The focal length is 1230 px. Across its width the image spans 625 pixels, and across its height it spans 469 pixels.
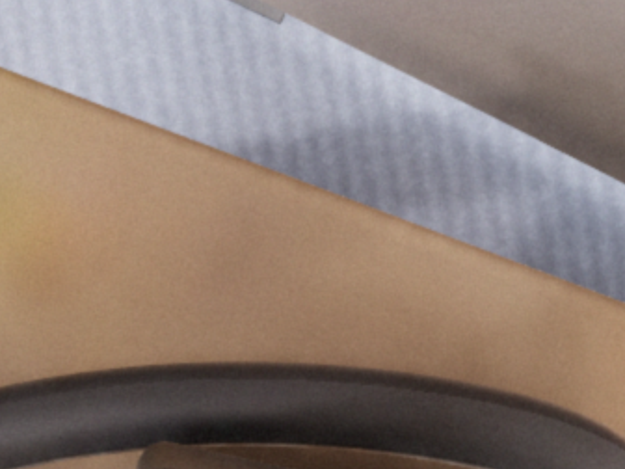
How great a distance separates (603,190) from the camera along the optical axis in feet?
2.743

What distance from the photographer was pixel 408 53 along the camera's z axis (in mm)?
717

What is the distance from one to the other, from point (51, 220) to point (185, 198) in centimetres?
2.5

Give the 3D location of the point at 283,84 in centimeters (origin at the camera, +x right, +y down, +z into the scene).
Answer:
(-1.9, -9.8, 80.6)

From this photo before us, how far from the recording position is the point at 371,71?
2.666 ft

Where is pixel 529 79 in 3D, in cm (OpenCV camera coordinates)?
(11.0, -7.9, 63.9)

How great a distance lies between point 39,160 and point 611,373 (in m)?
0.115

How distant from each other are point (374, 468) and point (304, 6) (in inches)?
20.56

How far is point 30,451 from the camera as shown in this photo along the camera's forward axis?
216mm

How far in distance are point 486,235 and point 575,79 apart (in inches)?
9.68

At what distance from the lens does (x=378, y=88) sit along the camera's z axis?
0.814 m

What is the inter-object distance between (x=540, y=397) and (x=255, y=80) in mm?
587

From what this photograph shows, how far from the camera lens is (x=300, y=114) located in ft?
2.652

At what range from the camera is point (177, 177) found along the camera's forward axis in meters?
0.226

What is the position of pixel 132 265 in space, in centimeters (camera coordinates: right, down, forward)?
(-3.3, 0.6, 22.6)

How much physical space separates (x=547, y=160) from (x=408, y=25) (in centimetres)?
22.2

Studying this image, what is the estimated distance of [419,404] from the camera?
0.225 m

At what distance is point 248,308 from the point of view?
229mm
